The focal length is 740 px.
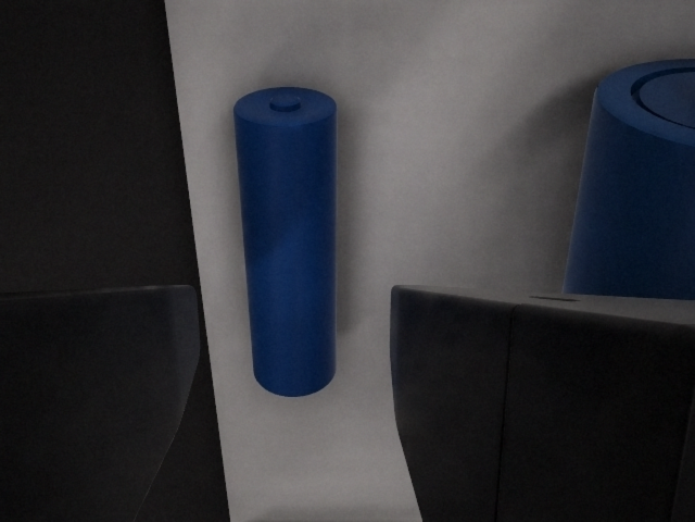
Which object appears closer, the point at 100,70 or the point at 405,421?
the point at 405,421

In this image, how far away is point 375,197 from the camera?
12.1 cm

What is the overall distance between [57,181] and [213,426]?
62 mm

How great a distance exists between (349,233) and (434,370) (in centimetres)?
5.7

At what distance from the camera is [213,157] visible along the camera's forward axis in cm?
11.7

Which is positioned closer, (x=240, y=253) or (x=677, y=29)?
(x=677, y=29)

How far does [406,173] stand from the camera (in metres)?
0.12

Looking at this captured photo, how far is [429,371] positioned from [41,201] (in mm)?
86

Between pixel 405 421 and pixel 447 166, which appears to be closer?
pixel 405 421

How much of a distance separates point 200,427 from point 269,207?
0.236ft

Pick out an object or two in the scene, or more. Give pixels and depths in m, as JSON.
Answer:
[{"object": "thin blue cylinder", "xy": [279, 129], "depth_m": 0.098}]

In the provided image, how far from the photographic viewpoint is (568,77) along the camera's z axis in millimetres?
109

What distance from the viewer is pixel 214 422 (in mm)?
157

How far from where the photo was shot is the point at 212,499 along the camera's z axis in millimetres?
171

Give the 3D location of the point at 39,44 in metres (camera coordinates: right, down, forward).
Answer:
(-0.047, -0.033, 0.113)

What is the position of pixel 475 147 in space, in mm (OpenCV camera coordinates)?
(20, -18, 116)

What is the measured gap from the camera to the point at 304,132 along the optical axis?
9.9cm

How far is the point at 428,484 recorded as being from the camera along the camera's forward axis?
0.07 meters
